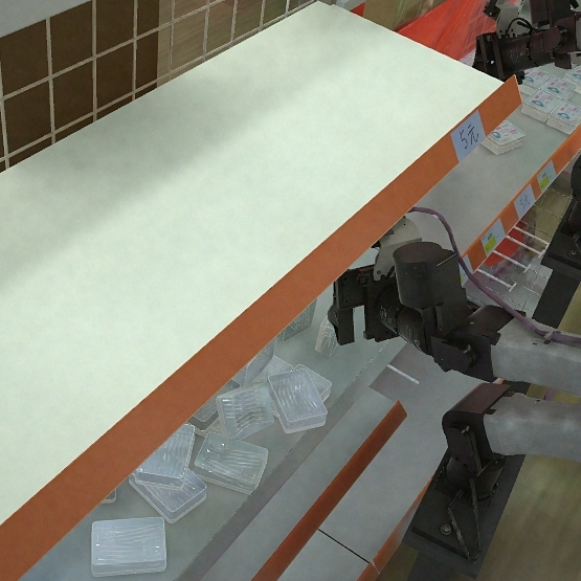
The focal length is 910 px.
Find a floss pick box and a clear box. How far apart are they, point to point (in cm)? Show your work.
Floss pick box: at (174, 510), depth ≈ 105.2 cm
Clear box: at (121, 540), depth ≈ 101.2 cm
Difference in the image plane ≈ 5.7 cm
Depth difference = 105.2 - 101.2 = 4.0 cm
Total distance = sqrt(difference in the image plane^2 + depth difference^2) = sqrt(5.7^2 + 4.0^2) = 7.0 cm
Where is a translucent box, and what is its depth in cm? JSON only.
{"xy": [561, 115], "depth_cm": 186.8}
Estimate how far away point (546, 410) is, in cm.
100.4
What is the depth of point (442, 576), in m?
1.252
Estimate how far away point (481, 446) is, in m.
1.063
